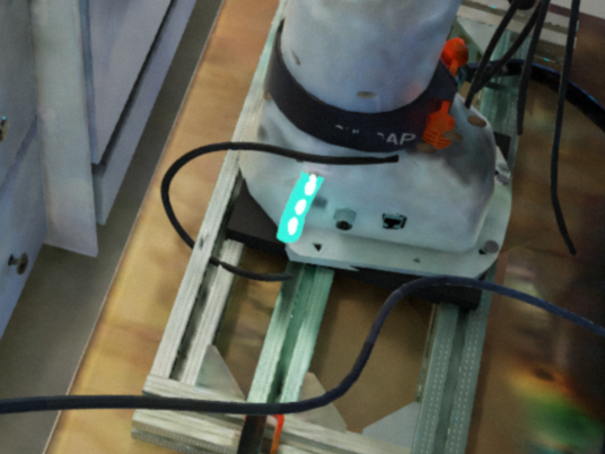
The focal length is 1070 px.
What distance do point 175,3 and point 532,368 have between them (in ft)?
3.48

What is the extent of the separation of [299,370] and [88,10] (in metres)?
0.63

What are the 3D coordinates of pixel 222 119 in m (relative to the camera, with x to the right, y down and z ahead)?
(-0.070, -0.094, 0.937)

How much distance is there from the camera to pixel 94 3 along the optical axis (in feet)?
4.11

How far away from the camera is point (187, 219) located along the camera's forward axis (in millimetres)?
877

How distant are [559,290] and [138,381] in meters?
0.36

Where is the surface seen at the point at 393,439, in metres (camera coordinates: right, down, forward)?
(0.065, 0.153, 0.763)

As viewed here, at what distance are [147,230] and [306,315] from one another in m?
0.16

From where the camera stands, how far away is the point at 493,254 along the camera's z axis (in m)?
0.84

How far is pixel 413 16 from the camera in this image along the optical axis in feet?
2.16

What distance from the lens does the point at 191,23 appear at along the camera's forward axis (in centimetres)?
203.9

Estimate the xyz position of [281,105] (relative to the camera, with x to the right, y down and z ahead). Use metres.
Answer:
(-0.015, -0.085, 0.751)

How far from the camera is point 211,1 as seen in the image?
2.08 meters

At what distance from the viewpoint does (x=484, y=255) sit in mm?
837

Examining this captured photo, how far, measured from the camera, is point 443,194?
2.560 feet

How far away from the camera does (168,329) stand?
78.2cm

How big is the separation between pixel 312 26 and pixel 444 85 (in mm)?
122
